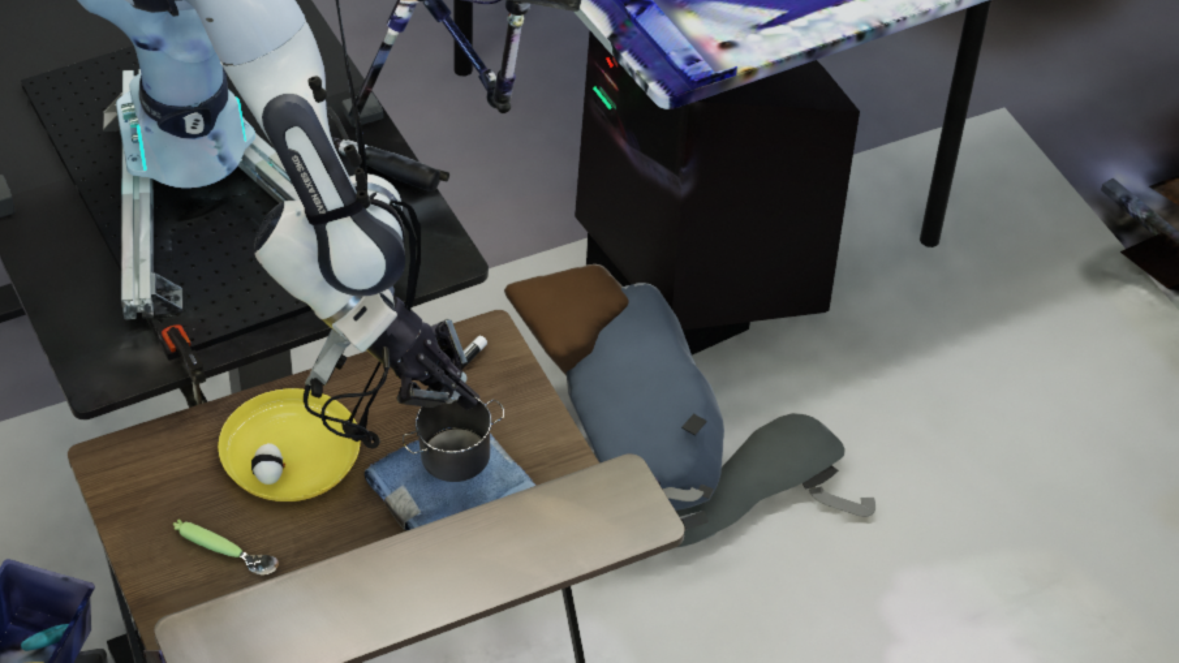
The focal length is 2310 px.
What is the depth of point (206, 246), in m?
3.195
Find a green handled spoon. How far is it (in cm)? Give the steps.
Location: (192, 529)
Endpoints: (174, 527), (274, 569)
Span in the image = √((274 − 174)² + (569 − 527)²) = 108 px
Physical span ≈ 14.3 cm
Depth = focal length × physical span / span in the image = 2310 × 14.3 / 108 = 305.9 cm
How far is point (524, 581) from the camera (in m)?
2.711
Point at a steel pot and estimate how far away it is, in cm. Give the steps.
Location: (451, 447)
Endpoints: (415, 421), (489, 447)
Span in the image = √((489 − 415)² + (447 − 421)²) = 78 px
Physical span ≈ 9.8 cm
Depth = focal length × physical span / span in the image = 2310 × 9.8 / 78 = 290.2 cm
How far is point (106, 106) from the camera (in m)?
3.391
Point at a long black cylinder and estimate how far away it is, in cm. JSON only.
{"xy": [401, 166], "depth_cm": 328.0}
